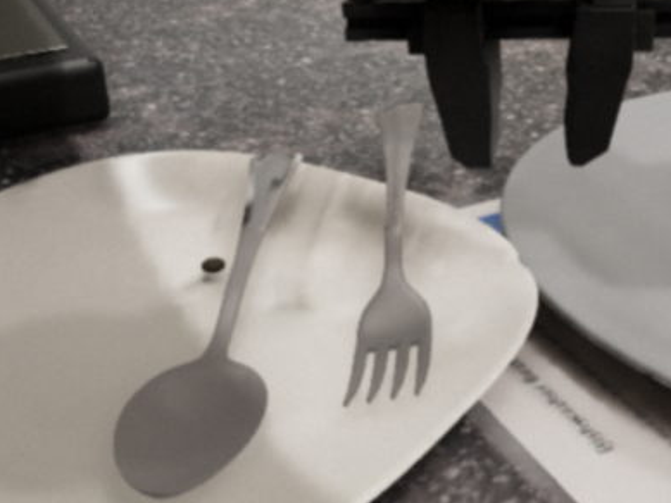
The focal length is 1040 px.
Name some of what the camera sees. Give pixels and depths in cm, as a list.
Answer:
- silver utensil (192, 419): 28.4 cm
- silver fork (382, 321): 31.6 cm

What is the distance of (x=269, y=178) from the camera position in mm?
387

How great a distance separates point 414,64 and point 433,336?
283mm

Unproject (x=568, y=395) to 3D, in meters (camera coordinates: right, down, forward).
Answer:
(0.067, 0.041, 0.295)

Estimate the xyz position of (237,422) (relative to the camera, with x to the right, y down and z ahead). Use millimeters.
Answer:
(-26, 45, 278)

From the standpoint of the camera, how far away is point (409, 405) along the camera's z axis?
0.27m

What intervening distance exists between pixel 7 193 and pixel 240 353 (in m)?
0.13

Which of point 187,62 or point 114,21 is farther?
point 114,21

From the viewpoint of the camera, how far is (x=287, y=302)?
0.34 meters

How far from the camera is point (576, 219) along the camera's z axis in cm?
36.3

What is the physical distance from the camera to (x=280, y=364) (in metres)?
0.31

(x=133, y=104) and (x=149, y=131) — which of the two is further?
(x=133, y=104)

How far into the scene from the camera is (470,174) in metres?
0.43

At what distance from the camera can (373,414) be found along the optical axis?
27.5 centimetres

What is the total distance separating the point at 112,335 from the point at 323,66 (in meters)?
0.28

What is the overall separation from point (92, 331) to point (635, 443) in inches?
6.59

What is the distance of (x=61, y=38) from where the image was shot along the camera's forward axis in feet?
1.66

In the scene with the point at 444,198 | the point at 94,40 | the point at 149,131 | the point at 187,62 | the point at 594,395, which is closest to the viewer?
the point at 594,395
